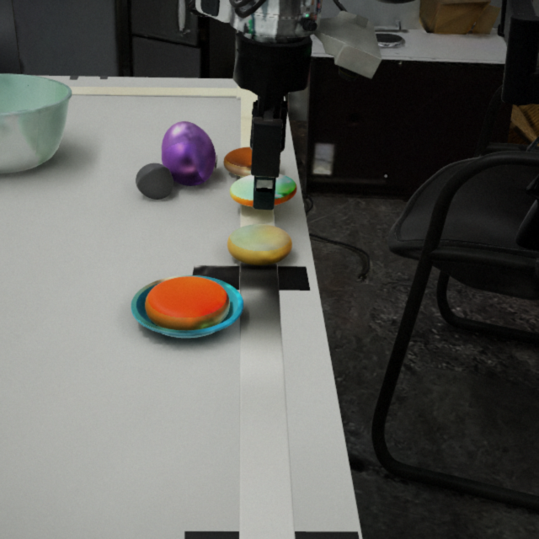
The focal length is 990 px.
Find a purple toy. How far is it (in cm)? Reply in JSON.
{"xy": [186, 165], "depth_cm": 107.0}
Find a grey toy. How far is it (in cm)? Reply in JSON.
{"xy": [146, 183], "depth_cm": 105.2}
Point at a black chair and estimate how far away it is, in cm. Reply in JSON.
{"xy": [472, 215], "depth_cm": 186.6}
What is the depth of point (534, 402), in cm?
212.2
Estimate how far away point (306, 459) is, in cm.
67.6
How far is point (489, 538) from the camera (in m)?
1.745
